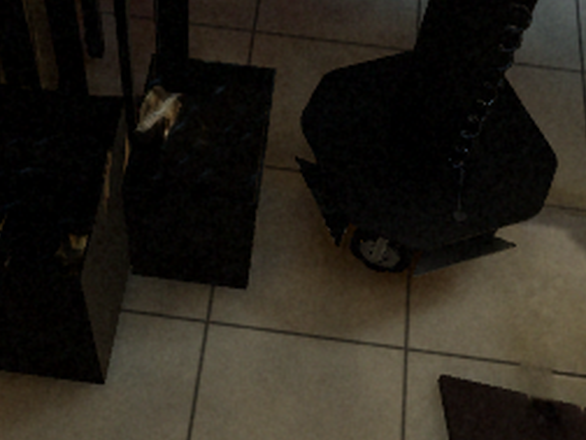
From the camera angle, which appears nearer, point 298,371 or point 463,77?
point 463,77

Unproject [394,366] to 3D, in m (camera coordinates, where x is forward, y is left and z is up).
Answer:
(2.001, -0.232, -0.338)

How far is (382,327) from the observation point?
2054 millimetres

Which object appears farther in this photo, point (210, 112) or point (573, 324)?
point (573, 324)

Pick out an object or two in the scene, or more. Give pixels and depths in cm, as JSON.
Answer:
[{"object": "black bin", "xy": [173, 220], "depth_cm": 184.3}]

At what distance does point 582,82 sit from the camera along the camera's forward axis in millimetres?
2541

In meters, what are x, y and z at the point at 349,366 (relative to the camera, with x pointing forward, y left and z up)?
(1.990, -0.130, -0.337)

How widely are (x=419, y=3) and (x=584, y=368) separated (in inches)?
46.77

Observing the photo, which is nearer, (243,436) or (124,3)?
(124,3)

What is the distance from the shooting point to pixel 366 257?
2083 mm

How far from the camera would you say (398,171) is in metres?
1.97

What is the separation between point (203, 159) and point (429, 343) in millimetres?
697

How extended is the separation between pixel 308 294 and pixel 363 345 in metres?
0.18

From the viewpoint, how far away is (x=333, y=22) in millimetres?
2579

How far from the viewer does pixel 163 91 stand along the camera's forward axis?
6.139 ft

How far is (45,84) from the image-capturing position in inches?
87.55

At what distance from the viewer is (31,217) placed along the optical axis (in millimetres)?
1697

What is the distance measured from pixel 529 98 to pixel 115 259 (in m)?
1.28
